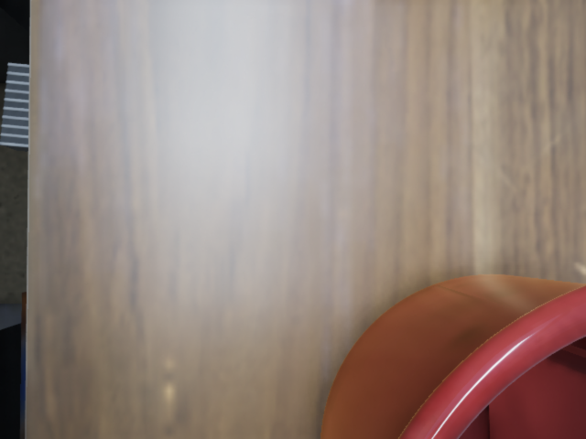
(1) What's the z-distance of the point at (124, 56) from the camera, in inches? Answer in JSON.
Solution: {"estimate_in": 5.8}
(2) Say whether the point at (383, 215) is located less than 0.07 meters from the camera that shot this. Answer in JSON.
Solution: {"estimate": false}
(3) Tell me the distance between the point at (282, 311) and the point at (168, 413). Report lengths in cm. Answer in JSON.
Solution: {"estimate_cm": 3.6}
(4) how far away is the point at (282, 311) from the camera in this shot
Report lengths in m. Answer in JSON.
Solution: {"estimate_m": 0.148}
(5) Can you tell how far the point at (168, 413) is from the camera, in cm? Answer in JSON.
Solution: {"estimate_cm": 14.6}
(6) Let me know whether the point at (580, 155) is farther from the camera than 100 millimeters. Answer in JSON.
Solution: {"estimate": true}
